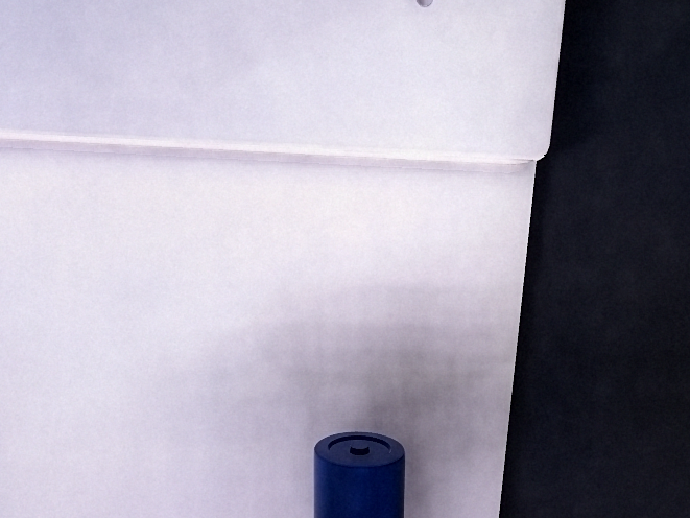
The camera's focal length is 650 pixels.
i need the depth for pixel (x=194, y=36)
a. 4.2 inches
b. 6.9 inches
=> a. 4.2 inches
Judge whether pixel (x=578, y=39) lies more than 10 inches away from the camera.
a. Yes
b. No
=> b. No
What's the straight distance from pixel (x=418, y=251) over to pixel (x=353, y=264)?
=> 0.5 inches
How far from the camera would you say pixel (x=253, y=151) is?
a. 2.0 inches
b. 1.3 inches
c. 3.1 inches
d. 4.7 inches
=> d. 4.7 inches
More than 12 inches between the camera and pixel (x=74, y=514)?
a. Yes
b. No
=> b. No
